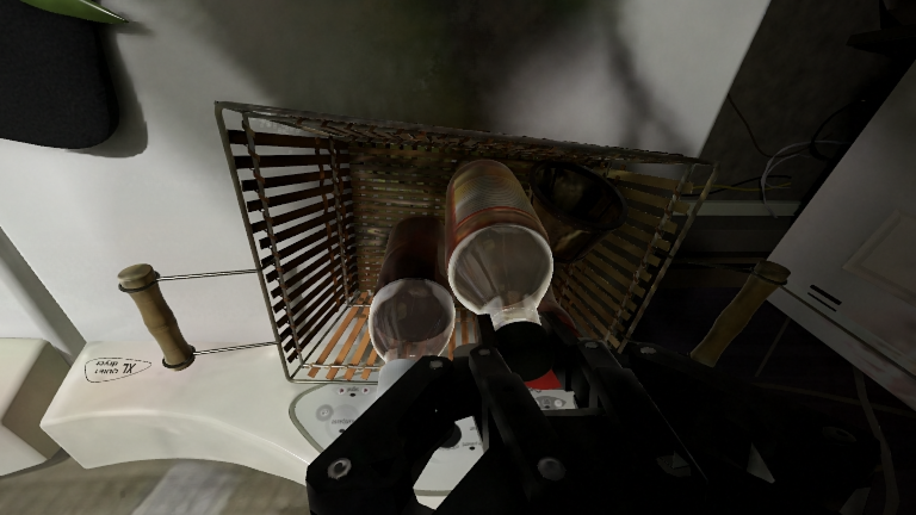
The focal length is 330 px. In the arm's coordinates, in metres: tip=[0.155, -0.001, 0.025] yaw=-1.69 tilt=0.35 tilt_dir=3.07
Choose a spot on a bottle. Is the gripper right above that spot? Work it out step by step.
Bottle: at (514, 265)
Where the gripper would land: (497, 273)
Gap right in the image: about 0.004 m
Gap up in the image: about 0.024 m
Image right, in the arm's axes = (cos(yaw), sin(yaw)) = (cos(-1.69), sin(-1.69)) = (-0.119, -0.993)
Image up, in the arm's axes = (-sin(yaw), cos(yaw)) = (0.993, -0.119)
Move = gap right * image right + gap up * image up = 0.004 * (-0.119, -0.993) + 0.024 * (0.993, -0.119) = (0.023, -0.007) m
Target = tip + move = (0.155, -0.001) + (0.023, -0.007) = (0.178, -0.008) m
Length of the move = sqrt(0.023^2 + (-0.007)^2) = 0.024 m
Lined up (within 0.02 m)? 0.024 >= 0.02, so no
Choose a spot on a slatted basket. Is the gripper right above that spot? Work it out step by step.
Slatted basket: at (743, 306)
Where the gripper would land: (497, 273)
Gap right in the image: about 0.201 m
Gap up in the image: about -0.056 m
Image right, in the arm's axes = (cos(yaw), sin(yaw)) = (cos(-1.69), sin(-1.69)) = (-0.119, -0.993)
Image up, in the arm's axes = (-sin(yaw), cos(yaw)) = (0.993, -0.119)
Move = gap right * image right + gap up * image up = 0.201 * (-0.119, -0.993) + (-0.056) * (0.993, -0.119) = (-0.080, -0.193) m
Target = tip + move = (0.155, -0.001) + (-0.080, -0.193) = (0.075, -0.194) m
Length of the move = sqrt((-0.080)^2 + (-0.193)^2) = 0.209 m
Lined up (within 0.02 m)? 0.209 >= 0.02, so no
